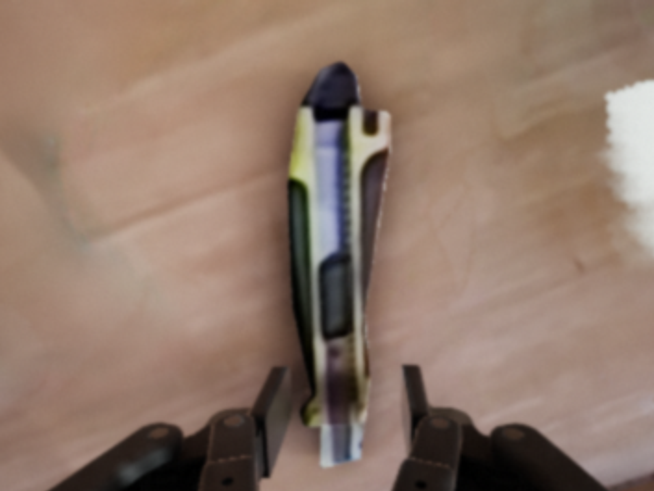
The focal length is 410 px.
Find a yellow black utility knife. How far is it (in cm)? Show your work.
Pixel: (327, 173)
Opposite edges: (316, 426), (347, 65)
Size in the image = √((347 - 316)² + (426 - 65)²) = 362 px
Actual size ≈ 13.6 cm
Depth = focal length × actual size / size in the image = 410 × 13.6 / 362 = 15.4 cm
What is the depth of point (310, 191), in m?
0.14
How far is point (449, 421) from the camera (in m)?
0.12
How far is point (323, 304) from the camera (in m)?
0.15
